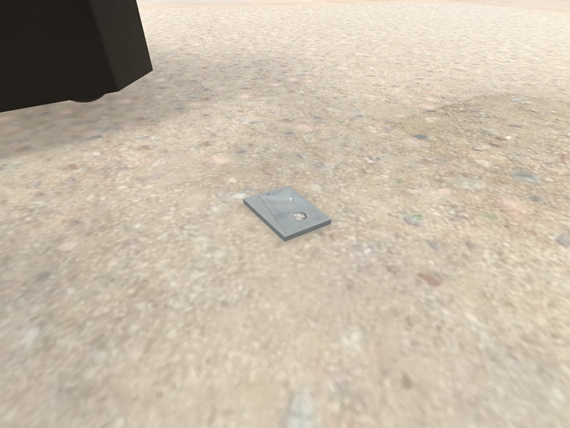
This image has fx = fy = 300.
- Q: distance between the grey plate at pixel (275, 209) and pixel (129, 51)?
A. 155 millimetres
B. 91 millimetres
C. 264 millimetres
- C. 264 millimetres
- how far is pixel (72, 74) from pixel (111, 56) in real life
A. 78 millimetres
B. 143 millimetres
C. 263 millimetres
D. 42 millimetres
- D. 42 millimetres
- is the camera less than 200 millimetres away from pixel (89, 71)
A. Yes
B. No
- B. No
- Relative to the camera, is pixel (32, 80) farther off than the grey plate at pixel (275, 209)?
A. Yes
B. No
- A. Yes
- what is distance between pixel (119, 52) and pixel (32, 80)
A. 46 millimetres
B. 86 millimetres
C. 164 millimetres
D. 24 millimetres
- B. 86 millimetres
